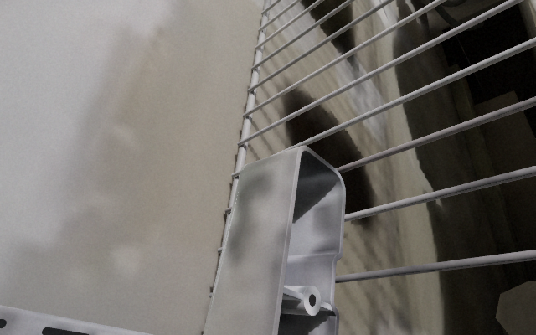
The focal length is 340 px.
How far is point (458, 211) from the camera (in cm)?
80.9
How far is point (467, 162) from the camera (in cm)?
115.5
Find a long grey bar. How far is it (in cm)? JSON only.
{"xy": [266, 280], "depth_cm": 10.9}
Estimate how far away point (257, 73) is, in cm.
27.2
